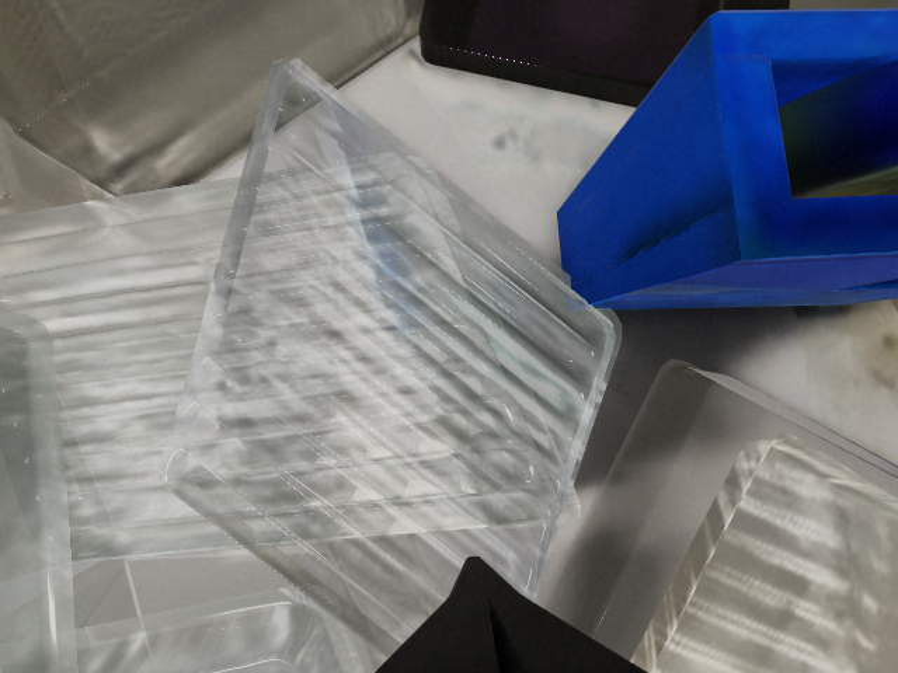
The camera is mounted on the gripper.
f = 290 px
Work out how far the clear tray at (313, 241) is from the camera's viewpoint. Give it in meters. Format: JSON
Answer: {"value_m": 0.11}
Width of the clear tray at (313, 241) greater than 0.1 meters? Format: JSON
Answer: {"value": true}
